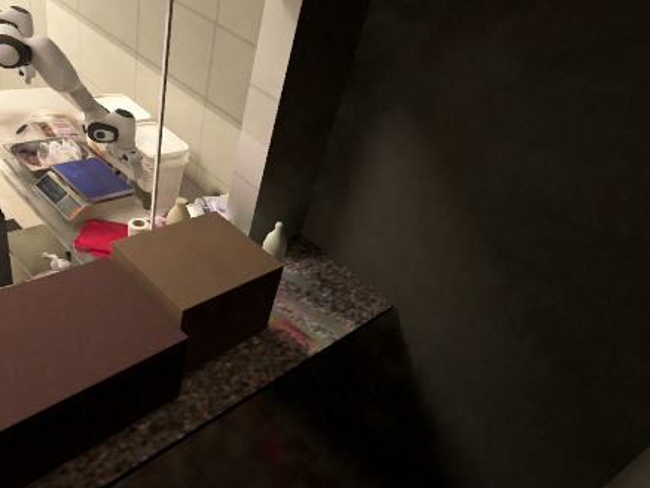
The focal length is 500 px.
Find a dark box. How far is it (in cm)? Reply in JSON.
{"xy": [23, 354], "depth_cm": 108.6}
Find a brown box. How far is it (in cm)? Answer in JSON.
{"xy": [204, 283], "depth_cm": 135.8}
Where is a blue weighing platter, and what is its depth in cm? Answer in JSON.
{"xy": [106, 185], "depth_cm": 228.4}
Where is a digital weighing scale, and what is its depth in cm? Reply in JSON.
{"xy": [49, 182], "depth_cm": 226.7}
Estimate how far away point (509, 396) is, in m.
1.768
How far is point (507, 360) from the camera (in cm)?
172.8
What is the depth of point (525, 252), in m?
1.568
